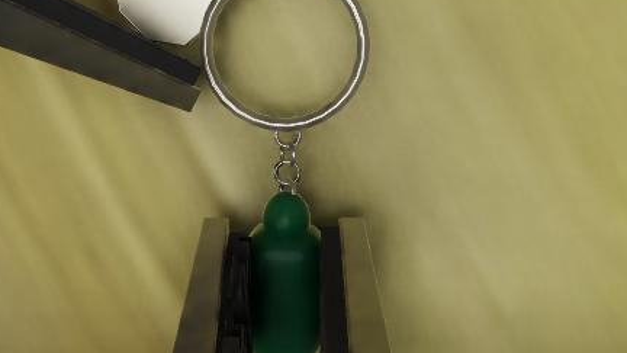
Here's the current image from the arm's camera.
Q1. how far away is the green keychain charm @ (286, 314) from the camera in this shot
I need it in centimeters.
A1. 14.4 centimeters

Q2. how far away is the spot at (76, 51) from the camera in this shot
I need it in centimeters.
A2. 11.8 centimeters

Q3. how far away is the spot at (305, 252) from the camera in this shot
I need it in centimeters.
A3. 14.2 centimeters

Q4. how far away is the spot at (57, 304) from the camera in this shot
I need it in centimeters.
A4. 15.5 centimeters

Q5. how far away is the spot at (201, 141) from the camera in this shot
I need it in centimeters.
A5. 15.3 centimeters

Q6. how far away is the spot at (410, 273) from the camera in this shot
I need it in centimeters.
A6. 15.6 centimeters

